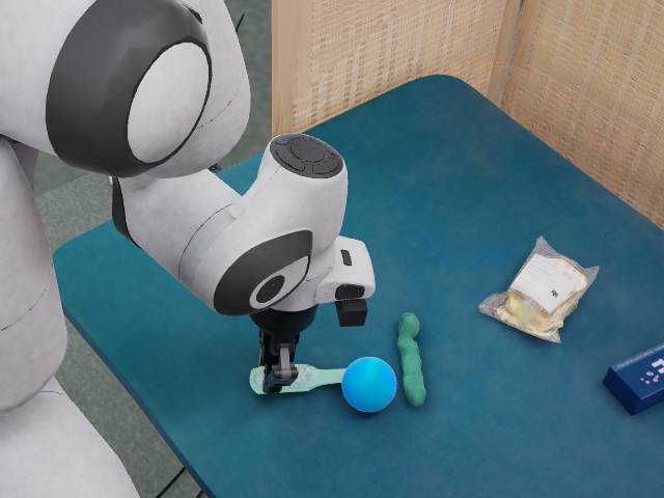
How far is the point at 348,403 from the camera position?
3.883 feet

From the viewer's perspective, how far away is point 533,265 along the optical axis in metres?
1.250

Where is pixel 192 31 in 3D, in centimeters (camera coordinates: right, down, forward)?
(-7.2, -11.2, 52.9)

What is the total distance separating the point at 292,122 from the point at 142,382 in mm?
473

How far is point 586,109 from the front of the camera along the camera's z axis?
1705 mm

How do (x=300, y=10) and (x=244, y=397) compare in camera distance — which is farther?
(x=300, y=10)

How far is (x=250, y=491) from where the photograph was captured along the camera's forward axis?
3.619ft

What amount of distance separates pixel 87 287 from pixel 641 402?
2.222ft

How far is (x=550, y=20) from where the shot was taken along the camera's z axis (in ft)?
5.461

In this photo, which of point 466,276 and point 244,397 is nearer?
point 244,397

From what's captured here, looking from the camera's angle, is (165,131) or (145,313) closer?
(165,131)

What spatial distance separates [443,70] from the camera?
5.377 ft

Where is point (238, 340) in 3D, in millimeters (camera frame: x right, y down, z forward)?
(-113, 110, 1236)

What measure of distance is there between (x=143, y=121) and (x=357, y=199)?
35.44 inches

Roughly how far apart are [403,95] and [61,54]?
109.4 cm

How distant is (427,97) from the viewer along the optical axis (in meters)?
1.557

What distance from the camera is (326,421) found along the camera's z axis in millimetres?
1165
